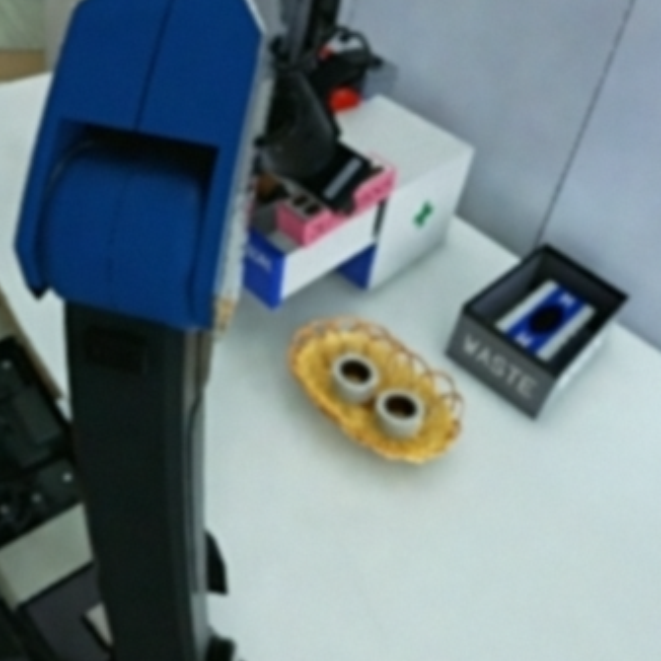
<question>Who's closer to the camera, pixel <482, 72> or pixel <259, 413>?</question>
<answer>Pretty sure it's pixel <259, 413>.</answer>
<question>Find the distance between pixel <439, 154> and the camera. In cm, please.</question>
<answer>The camera is 71.3 cm from pixel <439, 154>.</answer>
<question>From where this photo was taken, how far away is pixel <492, 103>, in cm?</question>
<answer>Around 75.5 cm.</answer>
